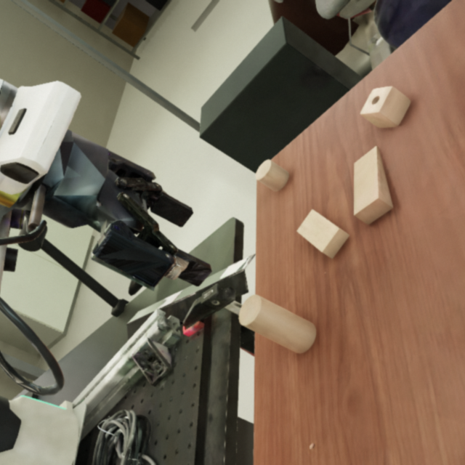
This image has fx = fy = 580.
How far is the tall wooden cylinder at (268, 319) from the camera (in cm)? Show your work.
Physical size ≈ 7.2 cm
Opposite edges: (241, 306), (313, 342)
Apparent size = sqrt((313 - 241)^2 + (342 - 306)^2) = 80 px
Distance from the camera = focal length * physical size / apparent size = 580 * 7.2 / 80 = 52.2 cm
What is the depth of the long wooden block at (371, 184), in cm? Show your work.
Physical size ≈ 3.1 cm
Opposite edges: (353, 189), (387, 181)
Apparent size = sqrt((387 - 353)^2 + (189 - 181)^2) = 35 px
Distance from the camera = focal length * physical size / apparent size = 580 * 3.1 / 35 = 51.4 cm
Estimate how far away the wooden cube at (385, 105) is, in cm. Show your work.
Physical size ≈ 4.4 cm
Opposite edges: (375, 126), (395, 88)
Apparent size = sqrt((395 - 375)^2 + (126 - 88)^2) = 43 px
Distance from the camera = focal length * physical size / apparent size = 580 * 4.4 / 43 = 59.3 cm
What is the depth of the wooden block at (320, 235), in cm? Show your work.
Physical size ≈ 2.9 cm
Opposite edges: (313, 246), (331, 221)
Apparent size = sqrt((331 - 313)^2 + (246 - 221)^2) = 31 px
Distance from the camera = focal length * physical size / apparent size = 580 * 2.9 / 31 = 54.3 cm
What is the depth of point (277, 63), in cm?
184.8
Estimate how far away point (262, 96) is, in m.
1.934
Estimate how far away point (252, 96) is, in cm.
194.0
